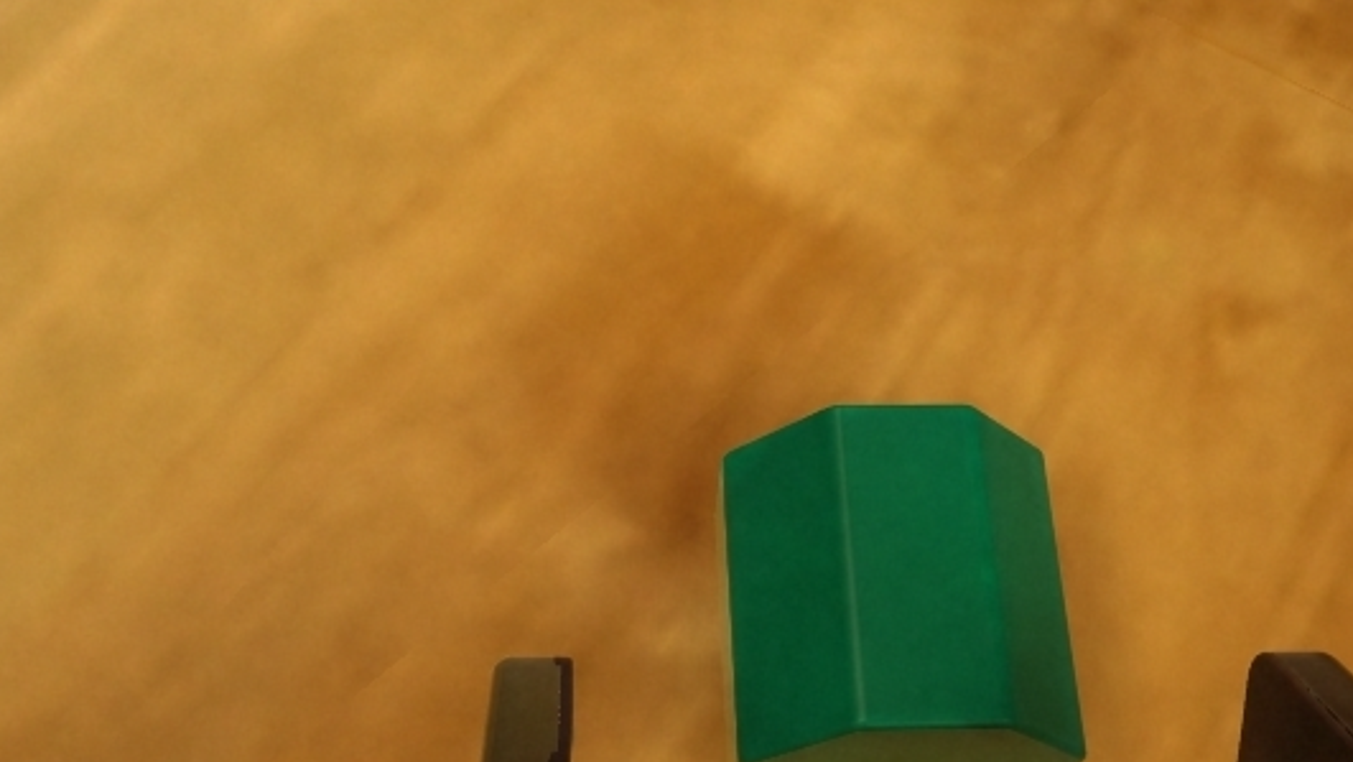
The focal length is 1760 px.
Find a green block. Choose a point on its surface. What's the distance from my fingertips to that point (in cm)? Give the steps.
Where the fingertips would meet: at (897, 720), depth ≈ 17.0 cm
Green block: at (898, 572), depth ≈ 18.3 cm
Forward = object depth - fingertip depth = 18.3 - 17.0 = 1.3 cm
Right of the fingertips ≈ 0.2 cm
Down from the fingertips ≈ -1.4 cm
Straight-line distance = sqrt(forward^2 + right^2 + down^2) = sqrt(1.3^2 + 0.2^2 + (-1.4)^2) = 1.9 cm
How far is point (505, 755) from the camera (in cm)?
13.9
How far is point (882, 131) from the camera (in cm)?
25.7
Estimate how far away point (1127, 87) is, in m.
0.26
